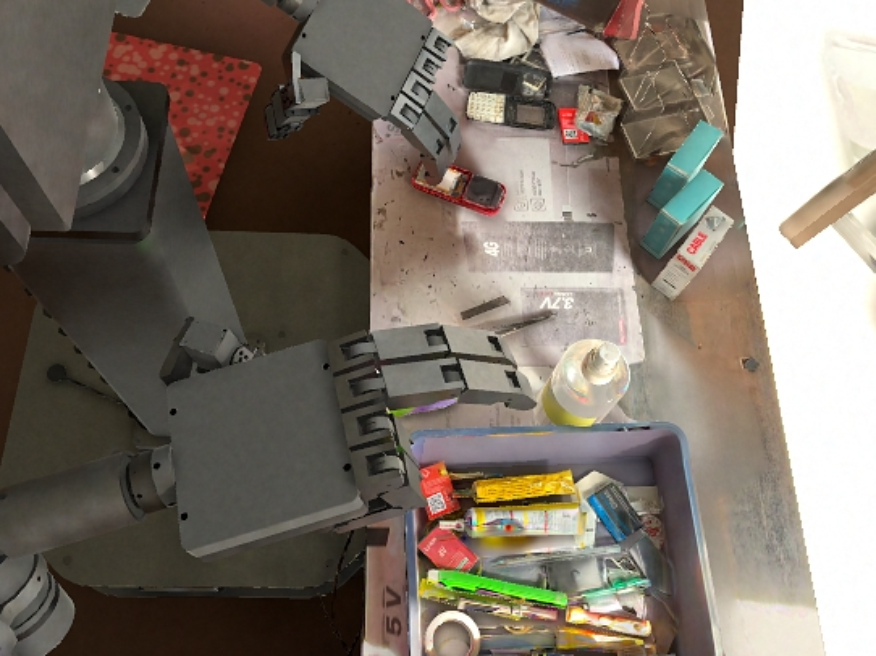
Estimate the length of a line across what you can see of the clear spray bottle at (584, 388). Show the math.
Real span: about 6.5 cm
Edge pixels: (554, 371), (613, 406)
Span in the image = sqrt((613 - 554)^2 + (406 - 371)^2) = 69 px
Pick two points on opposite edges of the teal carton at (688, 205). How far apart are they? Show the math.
Real span: about 11.8 cm
Edge pixels: (644, 250), (716, 178)
Span in the image = sqrt((716 - 644)^2 + (250 - 178)^2) = 102 px
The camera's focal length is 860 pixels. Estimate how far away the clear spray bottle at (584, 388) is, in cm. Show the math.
Depth = focal length * real span / span in the image = 860 * 6.5 / 69 = 81.0 cm
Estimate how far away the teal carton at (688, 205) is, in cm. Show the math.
Depth = focal length * real span / span in the image = 860 * 11.8 / 102 = 99.5 cm
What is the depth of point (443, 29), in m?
1.17
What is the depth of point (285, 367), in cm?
61.4
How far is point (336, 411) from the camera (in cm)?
59.1
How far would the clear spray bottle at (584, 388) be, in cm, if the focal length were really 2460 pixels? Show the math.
Depth = focal length * real span / span in the image = 2460 * 6.5 / 69 = 231.7 cm
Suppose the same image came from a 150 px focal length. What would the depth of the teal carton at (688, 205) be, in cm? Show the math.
Depth = focal length * real span / span in the image = 150 * 11.8 / 102 = 17.4 cm
